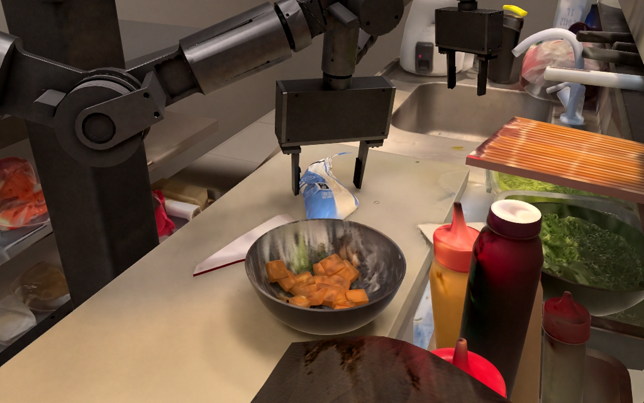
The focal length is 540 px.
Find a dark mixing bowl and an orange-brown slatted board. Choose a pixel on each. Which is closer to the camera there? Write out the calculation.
Dark mixing bowl: pixel (374, 269), depth ≈ 63.4 cm
Orange-brown slatted board: pixel (513, 144), depth ≈ 46.8 cm
Depths: 46.8 < 63.4
Closer: orange-brown slatted board
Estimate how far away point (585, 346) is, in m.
0.476
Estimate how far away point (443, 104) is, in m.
1.575
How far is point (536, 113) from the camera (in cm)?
147.7
